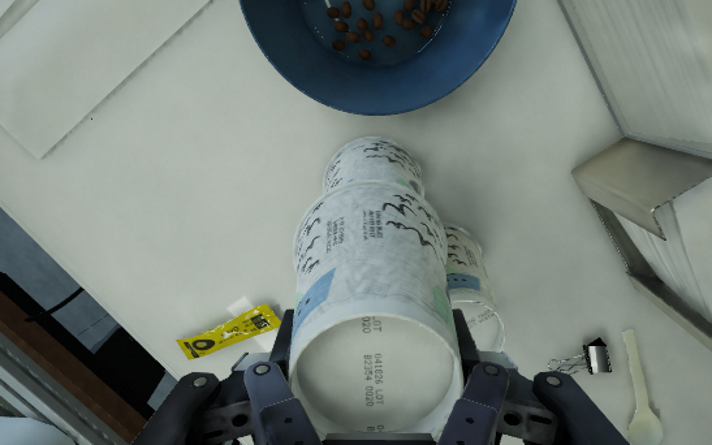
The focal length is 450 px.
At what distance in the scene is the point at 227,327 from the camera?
1.386ft

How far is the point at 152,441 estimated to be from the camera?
0.394ft

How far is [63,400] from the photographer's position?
0.607 metres

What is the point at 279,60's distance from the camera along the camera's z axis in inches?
11.55

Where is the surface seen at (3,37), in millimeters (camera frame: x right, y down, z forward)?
(-268, -141, 344)

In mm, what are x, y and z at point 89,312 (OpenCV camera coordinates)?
(-846, 288, 1424)

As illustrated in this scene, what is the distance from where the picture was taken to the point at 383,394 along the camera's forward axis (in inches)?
6.44

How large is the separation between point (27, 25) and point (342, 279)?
13.54 inches

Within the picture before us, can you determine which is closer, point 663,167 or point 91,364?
point 663,167

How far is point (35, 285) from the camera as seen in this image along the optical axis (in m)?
1.395

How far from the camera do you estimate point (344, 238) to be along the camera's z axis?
0.192m

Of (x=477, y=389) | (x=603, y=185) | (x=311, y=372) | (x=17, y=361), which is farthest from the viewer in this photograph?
(x=17, y=361)

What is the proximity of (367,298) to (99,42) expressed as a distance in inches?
12.68

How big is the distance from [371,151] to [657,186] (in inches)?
7.62

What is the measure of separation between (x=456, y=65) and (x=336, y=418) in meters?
0.237

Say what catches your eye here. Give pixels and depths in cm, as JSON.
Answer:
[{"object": "yellow packet", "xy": [247, 325], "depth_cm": 42.4}, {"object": "blue bowl", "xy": [300, 18], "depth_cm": 33.1}, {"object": "napkin holder", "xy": [656, 169], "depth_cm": 30.1}, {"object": "spoon", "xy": [646, 420], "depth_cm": 46.1}, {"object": "black binder clip", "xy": [598, 351], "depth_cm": 42.2}]

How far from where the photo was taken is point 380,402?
16.5 centimetres

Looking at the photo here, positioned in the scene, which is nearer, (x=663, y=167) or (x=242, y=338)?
(x=663, y=167)
